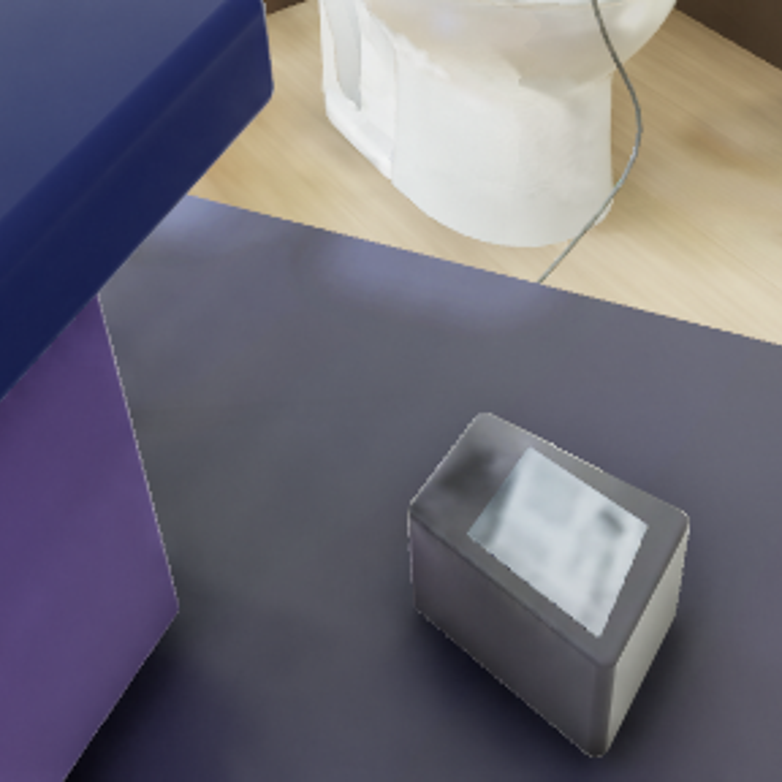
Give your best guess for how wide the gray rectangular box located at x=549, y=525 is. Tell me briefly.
The breadth of the gray rectangular box located at x=549, y=525 is about 6.6 centimetres.
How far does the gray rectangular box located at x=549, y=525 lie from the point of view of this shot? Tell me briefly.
The camera sees the gray rectangular box located at x=549, y=525 at a depth of 30.8 centimetres.
